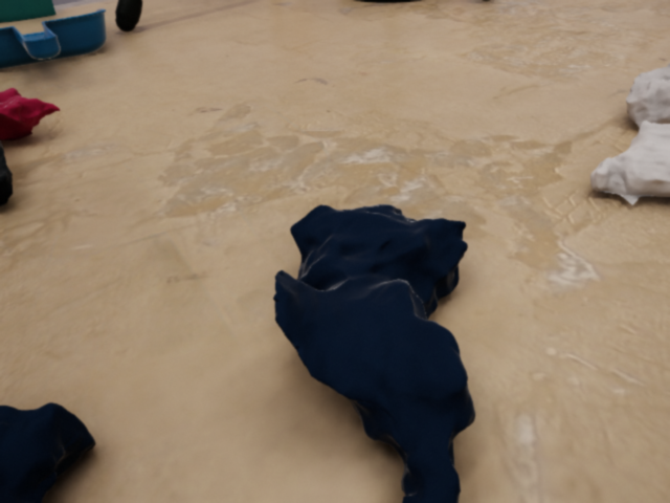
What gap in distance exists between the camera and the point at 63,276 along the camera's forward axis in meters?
0.17

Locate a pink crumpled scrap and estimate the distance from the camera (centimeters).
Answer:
(28, 112), 25.5 centimeters

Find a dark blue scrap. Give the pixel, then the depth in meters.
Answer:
[397, 381], 0.107 meters

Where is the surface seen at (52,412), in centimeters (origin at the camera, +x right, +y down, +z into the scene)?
(-5.5, 3.1, 10.6)

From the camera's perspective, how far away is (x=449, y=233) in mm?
153

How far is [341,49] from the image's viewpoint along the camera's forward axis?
1.233ft

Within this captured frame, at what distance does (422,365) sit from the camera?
0.11 meters

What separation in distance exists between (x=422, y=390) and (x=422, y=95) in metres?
0.22

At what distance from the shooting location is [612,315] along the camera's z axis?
0.15 metres

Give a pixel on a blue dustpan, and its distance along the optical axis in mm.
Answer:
[87, 33], 380 mm

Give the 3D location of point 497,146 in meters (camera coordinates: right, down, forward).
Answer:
(0.072, -0.046, 0.240)

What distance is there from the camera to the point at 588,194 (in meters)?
0.20

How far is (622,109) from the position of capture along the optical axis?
0.879 feet

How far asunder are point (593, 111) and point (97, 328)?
24.2cm

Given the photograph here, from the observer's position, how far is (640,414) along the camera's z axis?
122 millimetres

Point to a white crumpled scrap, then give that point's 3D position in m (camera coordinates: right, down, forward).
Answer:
[653, 174], at (0.111, -0.027, 0.190)

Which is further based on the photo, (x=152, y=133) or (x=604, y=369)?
(x=152, y=133)

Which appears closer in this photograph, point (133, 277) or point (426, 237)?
point (426, 237)

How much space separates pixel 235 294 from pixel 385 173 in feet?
0.30

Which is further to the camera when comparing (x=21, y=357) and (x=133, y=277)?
(x=133, y=277)

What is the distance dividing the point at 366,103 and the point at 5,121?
17.5 centimetres
